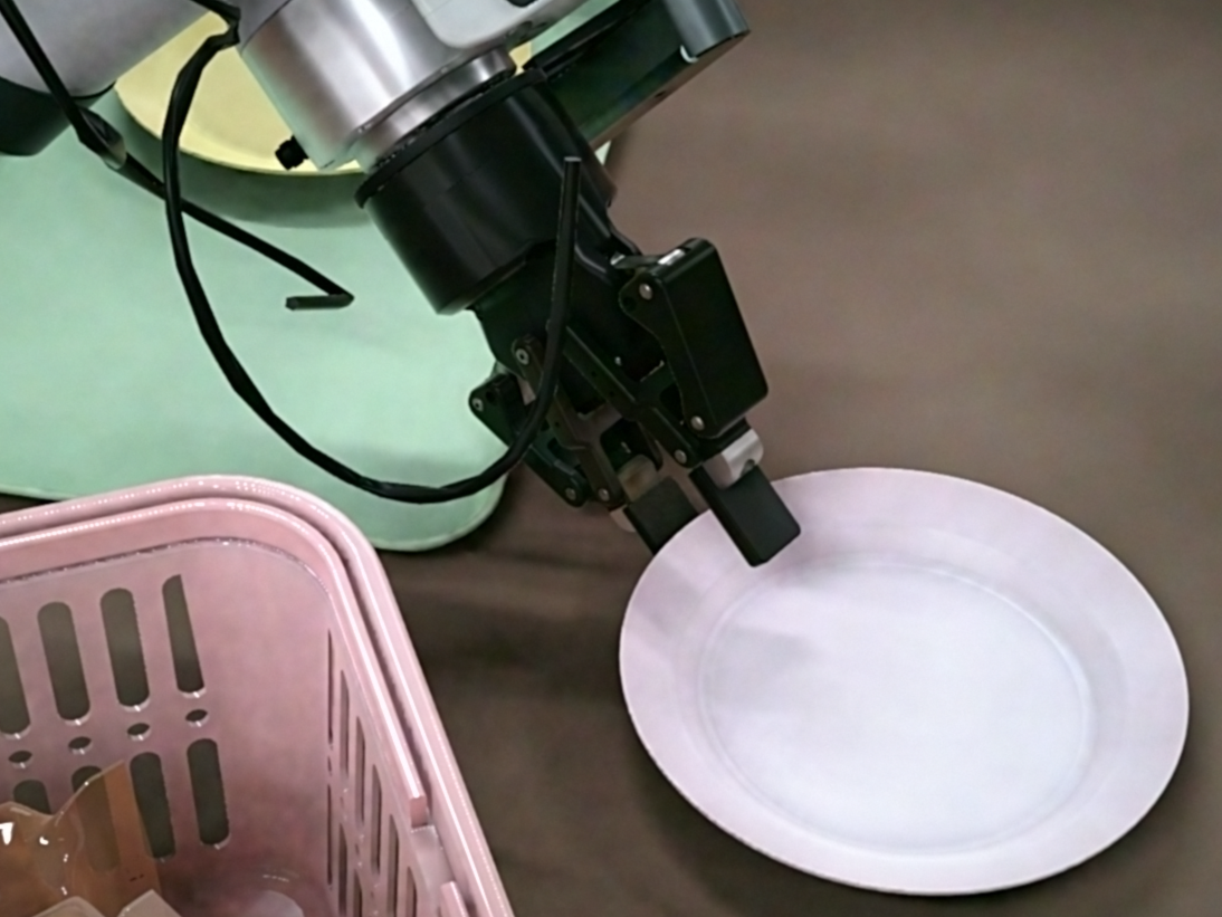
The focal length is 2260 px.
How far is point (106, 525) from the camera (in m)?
0.593
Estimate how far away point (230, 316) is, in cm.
89.3
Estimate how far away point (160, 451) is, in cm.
83.6
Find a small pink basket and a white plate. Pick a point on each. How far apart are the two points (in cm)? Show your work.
Small pink basket: pixel (283, 882), depth ≈ 69.2 cm
White plate: pixel (942, 687), depth ≈ 75.3 cm
Difference in the image plane ≈ 22.0 cm
Depth difference = 75.3 − 69.2 = 6.1 cm
Straight-line distance = √(difference in the image plane² + depth difference²) = √(22.0² + 6.1²) = 22.8 cm
